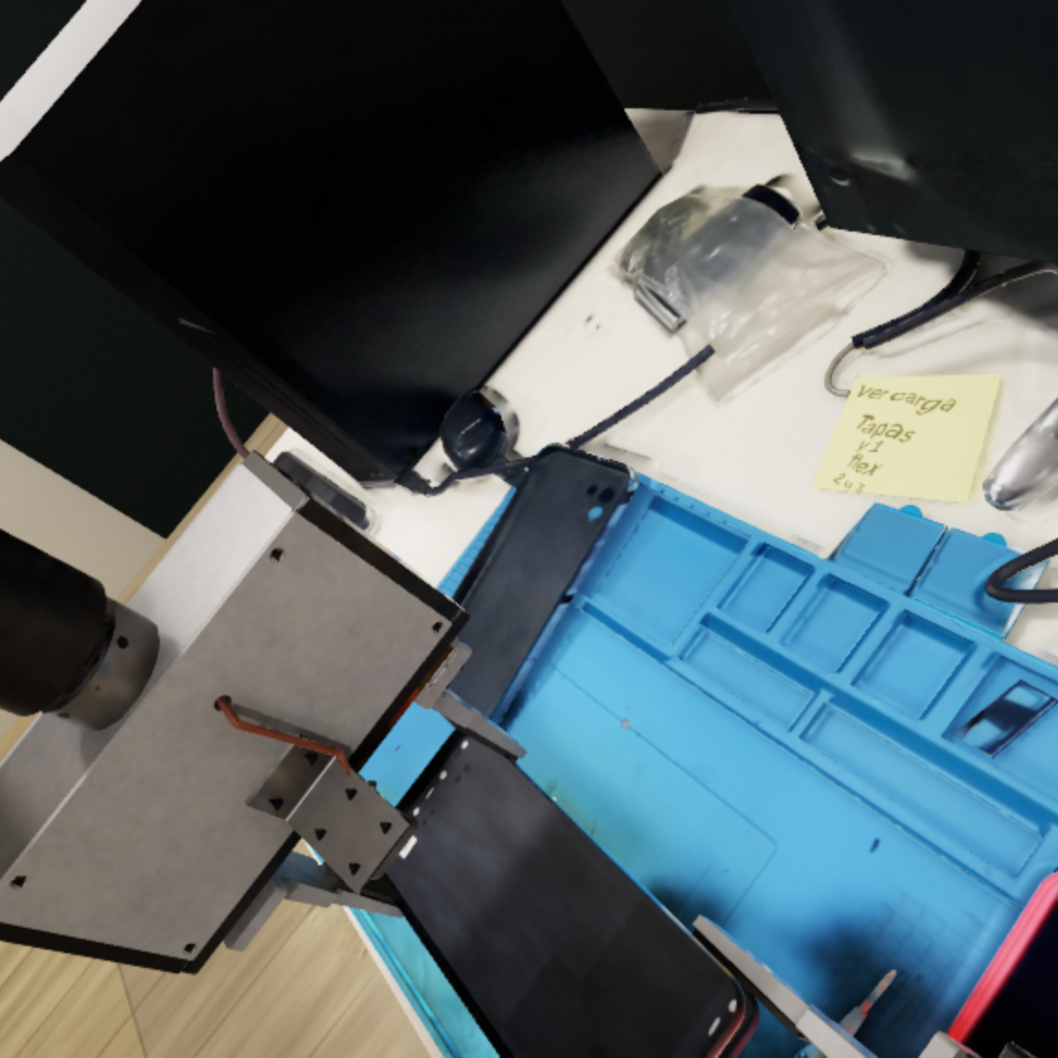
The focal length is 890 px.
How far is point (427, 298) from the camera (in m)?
0.639
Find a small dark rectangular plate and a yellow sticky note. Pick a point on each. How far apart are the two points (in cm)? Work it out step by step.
Small dark rectangular plate: pixel (979, 733), depth ≈ 36.5 cm
Yellow sticky note: pixel (924, 452), depth ≈ 44.5 cm
Gap across the image ≈ 12.4 cm
Depth gap = 44.5 − 36.5 = 8.0 cm
Distance = √(gap across the image² + depth gap²) = √(12.4² + 8.0²) = 14.8 cm
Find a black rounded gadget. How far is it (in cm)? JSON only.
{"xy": [465, 430], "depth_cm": 64.4}
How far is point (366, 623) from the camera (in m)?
0.281
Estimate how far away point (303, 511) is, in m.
0.253
